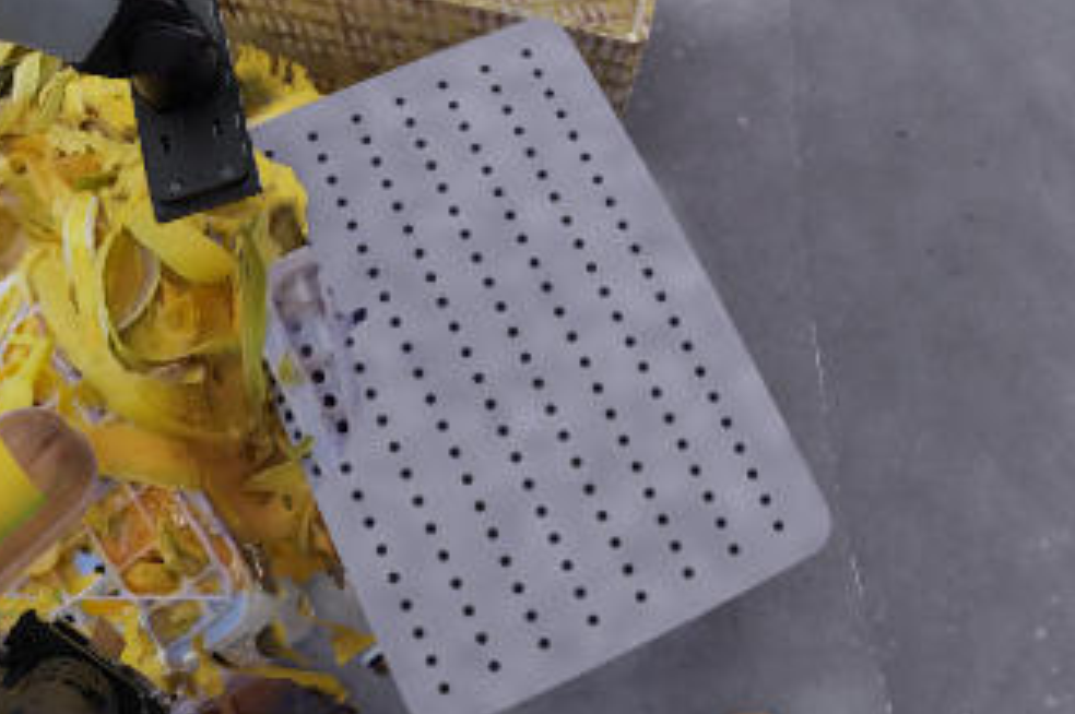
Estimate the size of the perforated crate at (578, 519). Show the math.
Physical size: about 48.5 cm
Edge pixels: (356, 85), (636, 644)
Size in pixels = sqrt((636 - 356)^2 + (644 - 85)^2) = 625 px
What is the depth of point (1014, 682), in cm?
88.9
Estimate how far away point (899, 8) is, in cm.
115.8
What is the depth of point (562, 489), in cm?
69.5
